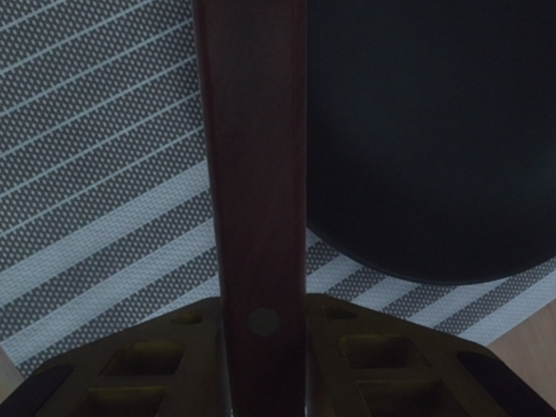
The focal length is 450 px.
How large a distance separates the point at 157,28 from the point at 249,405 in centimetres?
14.5

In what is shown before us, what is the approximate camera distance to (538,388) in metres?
0.25

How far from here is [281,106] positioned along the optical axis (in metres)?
0.06

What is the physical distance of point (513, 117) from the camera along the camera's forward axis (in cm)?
20.6

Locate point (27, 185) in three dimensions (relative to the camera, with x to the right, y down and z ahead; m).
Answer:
(-0.094, -0.009, 0.164)

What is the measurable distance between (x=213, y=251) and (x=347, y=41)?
101 millimetres

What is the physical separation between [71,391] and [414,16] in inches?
7.35

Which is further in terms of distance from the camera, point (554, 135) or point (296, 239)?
point (554, 135)

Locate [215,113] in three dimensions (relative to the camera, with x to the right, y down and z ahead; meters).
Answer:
(-0.009, -0.013, 0.062)

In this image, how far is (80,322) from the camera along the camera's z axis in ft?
0.57

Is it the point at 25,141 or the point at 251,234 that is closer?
the point at 251,234

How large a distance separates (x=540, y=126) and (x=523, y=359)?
0.12m

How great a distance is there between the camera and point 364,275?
0.21 metres

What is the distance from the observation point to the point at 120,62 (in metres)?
0.17

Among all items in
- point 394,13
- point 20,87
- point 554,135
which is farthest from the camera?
point 554,135

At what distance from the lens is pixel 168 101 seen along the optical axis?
0.573ft

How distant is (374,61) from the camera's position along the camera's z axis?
186mm

